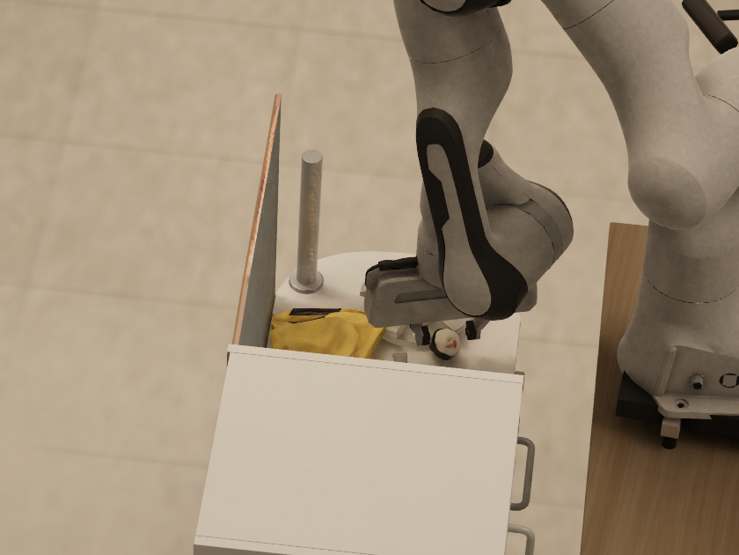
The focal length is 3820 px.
**How far is pixel 634,18 from where the picture was taken, in meters? Digits only.**
4.01

**distance from camera to pixel 697,195, in meters? Digits only.**
3.99

**So how far is pixel 733,293 from pixel 559,212, in meters? Digits only.**
0.23

**What distance is pixel 469,472 from the camera at, in meters? Digits only.**
3.86

**For the log: distance between pixel 634,18 and pixel 469,472, in meters? Digits only.**
0.52

**From the camera, how far is pixel 559,212, in meters? Digits only.**
4.29

